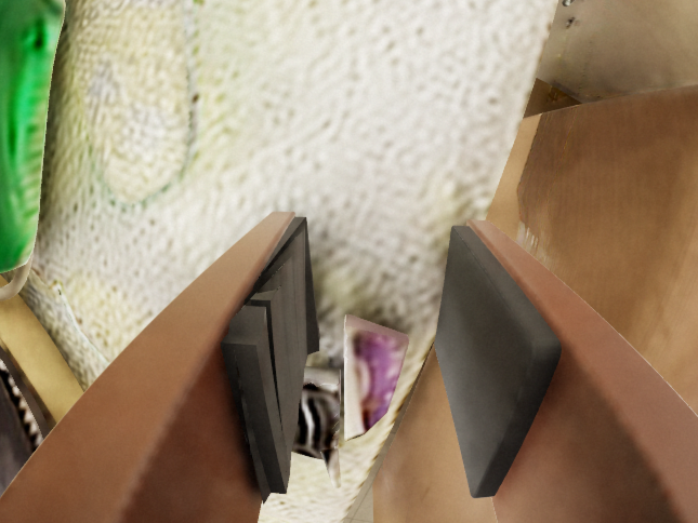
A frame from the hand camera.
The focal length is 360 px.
Looking at this photo, what's the depth of the spot at (62, 305)?
3 inches
Of the spot at (524, 498) and the spot at (96, 308), which one is farther from the camera?
The spot at (96, 308)
Could you estimate how far the spot at (579, 2) is from the camera?
15 inches
If you measured straight from the spot at (62, 305) to the spot at (147, 162) with a ruler, what would you get?
2 inches
